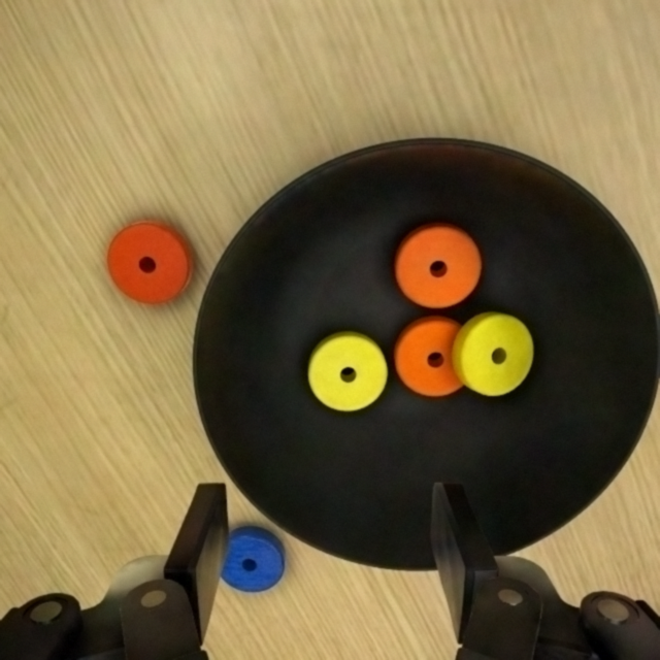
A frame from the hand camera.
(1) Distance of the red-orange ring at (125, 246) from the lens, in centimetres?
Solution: Roughly 26.8 cm from the viewpoint.
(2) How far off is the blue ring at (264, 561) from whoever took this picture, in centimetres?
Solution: Estimated at 32.0 cm.
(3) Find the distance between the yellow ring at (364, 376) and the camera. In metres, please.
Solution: It's roughly 0.278 m from the lens.
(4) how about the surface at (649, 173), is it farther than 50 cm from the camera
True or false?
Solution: false
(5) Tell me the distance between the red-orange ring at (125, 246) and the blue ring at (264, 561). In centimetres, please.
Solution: About 17.8 cm, straight-line.
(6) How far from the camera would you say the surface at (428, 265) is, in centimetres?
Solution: Approximately 25.9 cm.
